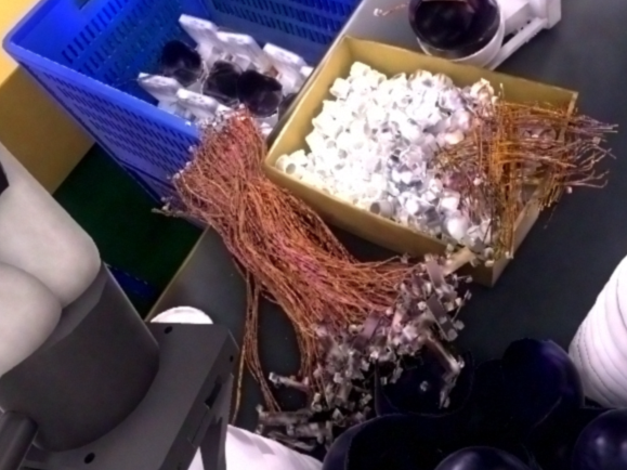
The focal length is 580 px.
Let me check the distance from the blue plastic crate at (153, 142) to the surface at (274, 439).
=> 67.5 cm
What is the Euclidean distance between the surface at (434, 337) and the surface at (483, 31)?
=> 36.6 cm
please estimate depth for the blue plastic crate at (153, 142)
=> 110.9 cm
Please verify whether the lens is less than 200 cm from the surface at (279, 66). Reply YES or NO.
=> YES
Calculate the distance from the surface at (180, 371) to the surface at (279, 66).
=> 114.7 cm
